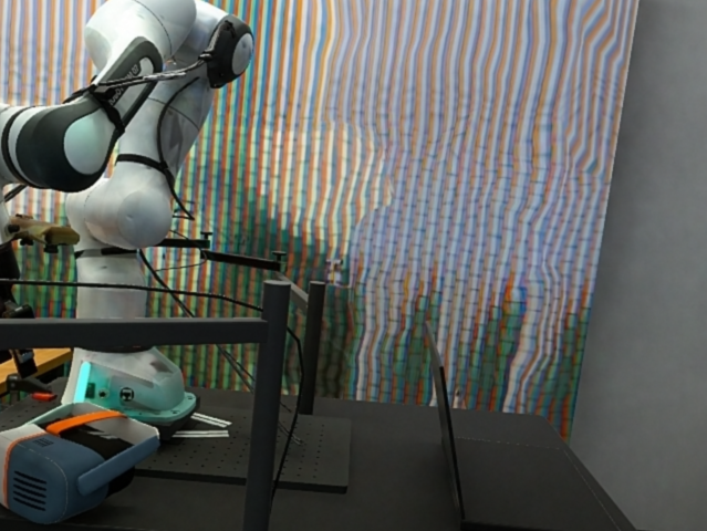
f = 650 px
lens-to-headset at pixel (42, 481) distance: 82.6 cm.
estimated depth of the laptop at pixel (536, 502): 101.0 cm.
far object the spot at pixel (30, 227) vs the spot at pixel (107, 229): The spot at pixel (107, 229).
distance the spot at pixel (201, 33) to the spot at pixel (183, 60): 6.1 cm.
distance from camera to the spot at pixel (201, 33): 105.8 cm.
